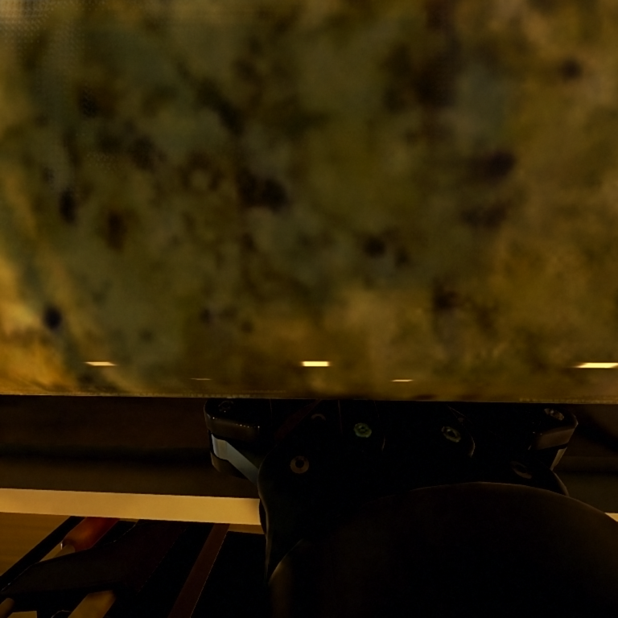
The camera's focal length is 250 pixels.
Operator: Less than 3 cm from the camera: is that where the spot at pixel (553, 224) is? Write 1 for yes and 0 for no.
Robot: 0
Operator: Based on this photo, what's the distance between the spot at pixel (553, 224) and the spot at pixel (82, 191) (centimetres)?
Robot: Approx. 9.3 cm
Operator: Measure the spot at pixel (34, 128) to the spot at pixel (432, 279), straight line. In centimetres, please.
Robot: Approx. 8.8 cm
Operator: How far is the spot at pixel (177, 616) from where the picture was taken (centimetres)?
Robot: Approx. 19.1 cm
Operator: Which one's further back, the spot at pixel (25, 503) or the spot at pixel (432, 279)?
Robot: The spot at pixel (25, 503)
